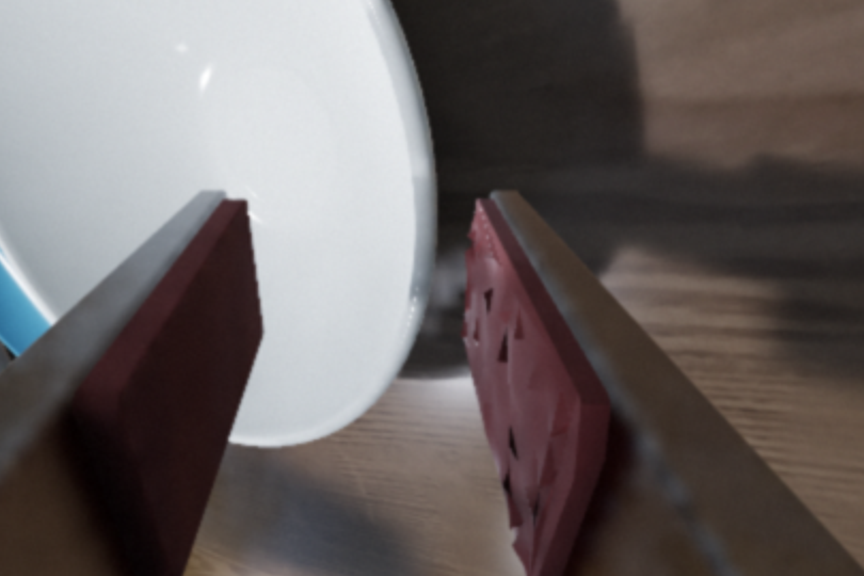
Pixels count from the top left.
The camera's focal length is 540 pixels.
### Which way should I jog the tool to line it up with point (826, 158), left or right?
My answer: right.

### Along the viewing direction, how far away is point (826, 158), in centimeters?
Roughly 11.0 cm.

